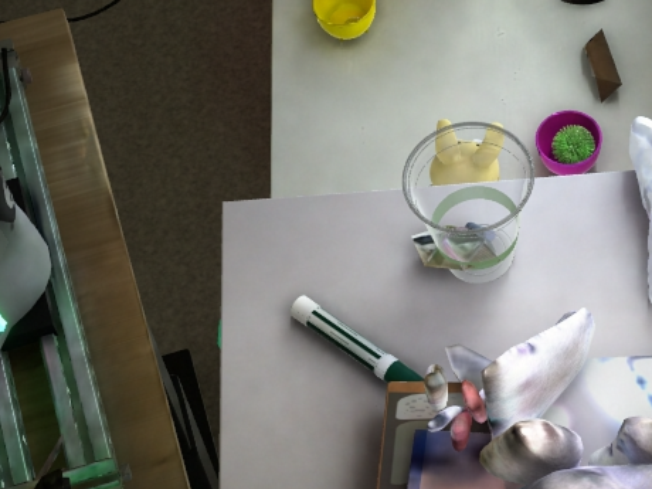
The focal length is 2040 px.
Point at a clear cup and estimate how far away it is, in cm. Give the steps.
Location: (488, 177)
Opposite edges: (446, 259), (483, 122)
Apparent size = √((483 − 446)² + (259 − 122)²) = 142 px
Actual size ≈ 10.4 cm
Distance from the camera = focal length × actual size / apparent size = 2040 × 10.4 / 142 = 149.4 cm
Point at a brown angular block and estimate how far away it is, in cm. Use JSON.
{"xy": [605, 71], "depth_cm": 183.8}
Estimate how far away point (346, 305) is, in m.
1.526
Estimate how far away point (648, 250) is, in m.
1.525
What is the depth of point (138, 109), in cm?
293.8
